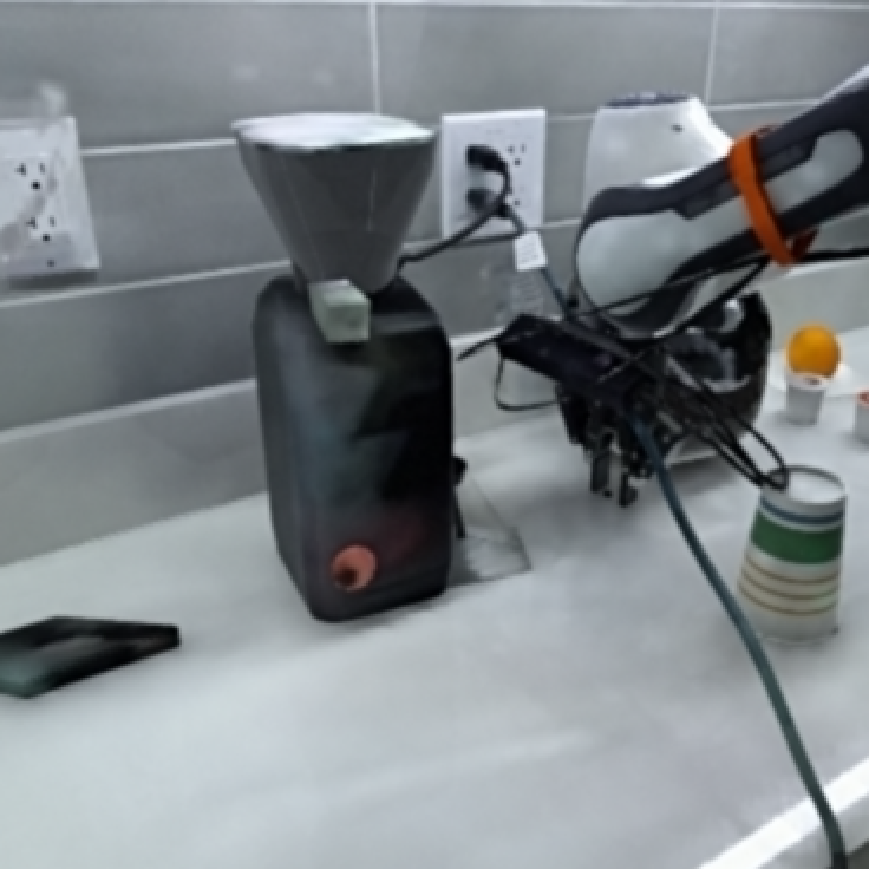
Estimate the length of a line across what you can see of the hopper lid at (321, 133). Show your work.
Physical size: about 13.3 cm
Edge pixels: (233, 133), (439, 133)
Apparent size = 439 - 233 = 206 px
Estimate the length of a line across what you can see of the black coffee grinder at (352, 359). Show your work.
Physical size: about 33.0 cm
Edge pixels: (337, 151), (371, 616)
Apparent size = sqrt((371 - 337)^2 + (616 - 151)^2) = 466 px
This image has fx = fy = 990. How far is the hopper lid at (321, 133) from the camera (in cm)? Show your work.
Distance = focal length * physical size / apparent size = 990 * 13.3 / 206 = 63.9 cm
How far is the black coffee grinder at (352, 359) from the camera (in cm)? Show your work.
Distance = focal length * physical size / apparent size = 990 * 33.0 / 466 = 70.1 cm
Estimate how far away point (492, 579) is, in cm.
79.8
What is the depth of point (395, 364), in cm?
66.8
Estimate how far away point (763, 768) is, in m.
0.623
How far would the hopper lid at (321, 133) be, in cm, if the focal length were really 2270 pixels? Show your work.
Distance = focal length * physical size / apparent size = 2270 * 13.3 / 206 = 146.6 cm
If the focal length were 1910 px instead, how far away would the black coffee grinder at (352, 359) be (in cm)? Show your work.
Distance = focal length * physical size / apparent size = 1910 * 33.0 / 466 = 135.3 cm
